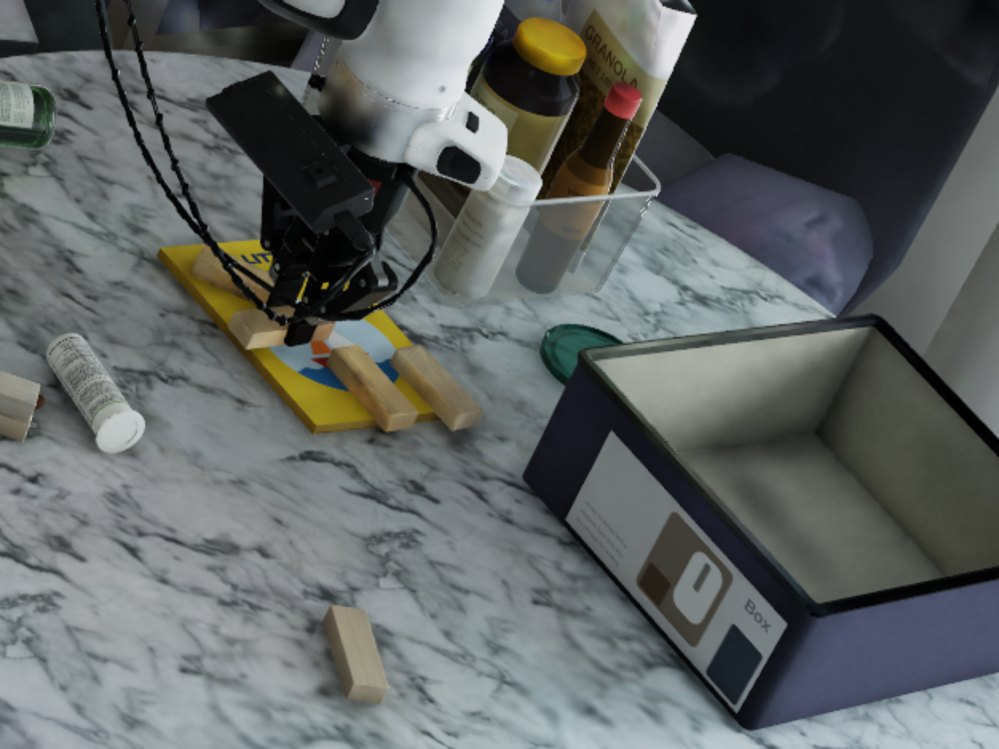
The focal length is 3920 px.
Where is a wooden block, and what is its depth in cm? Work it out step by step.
Pixel: (366, 371)
Edges: (337, 348), (406, 427)
Size in pixels = √((406 - 337)² + (427 - 348)²) = 105 px
Physical size ≈ 7.7 cm
Depth = focal length · physical size / size in pixels = 3920 · 7.7 / 105 = 287.5 cm
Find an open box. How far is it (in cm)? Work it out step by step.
Pixel: (789, 569)
Edges: (641, 342), (963, 680)
Size in pixels = √((963 - 641)² + (680 - 342)²) = 467 px
Physical size ≈ 32.7 cm
Depth = focal length · physical size / size in pixels = 3920 · 32.7 / 467 = 274.5 cm
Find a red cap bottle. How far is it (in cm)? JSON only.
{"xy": [588, 163], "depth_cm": 288.7}
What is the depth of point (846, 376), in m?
2.918
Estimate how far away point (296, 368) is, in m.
2.739
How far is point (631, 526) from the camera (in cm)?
267.7
